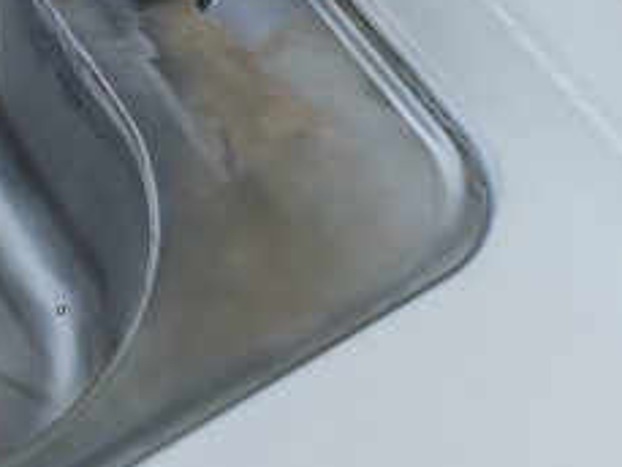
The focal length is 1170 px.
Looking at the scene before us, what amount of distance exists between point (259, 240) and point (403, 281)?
0.05 metres

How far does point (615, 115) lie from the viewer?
18.80 inches

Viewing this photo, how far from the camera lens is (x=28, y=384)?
0.59 metres

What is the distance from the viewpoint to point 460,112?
0.47 m

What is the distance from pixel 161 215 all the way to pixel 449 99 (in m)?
0.12

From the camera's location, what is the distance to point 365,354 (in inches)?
16.66

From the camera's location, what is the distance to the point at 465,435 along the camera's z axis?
0.42m

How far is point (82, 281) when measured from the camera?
23.64 inches

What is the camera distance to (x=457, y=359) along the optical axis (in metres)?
0.43

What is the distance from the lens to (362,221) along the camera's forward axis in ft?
1.50

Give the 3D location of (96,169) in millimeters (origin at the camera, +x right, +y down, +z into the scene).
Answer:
(-96, -28, 524)

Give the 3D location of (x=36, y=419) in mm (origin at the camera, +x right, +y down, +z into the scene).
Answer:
(-136, 93, 580)

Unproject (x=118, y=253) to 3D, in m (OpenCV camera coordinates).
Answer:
(-0.090, 0.010, 0.545)

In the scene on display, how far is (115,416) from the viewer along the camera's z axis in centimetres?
40.9
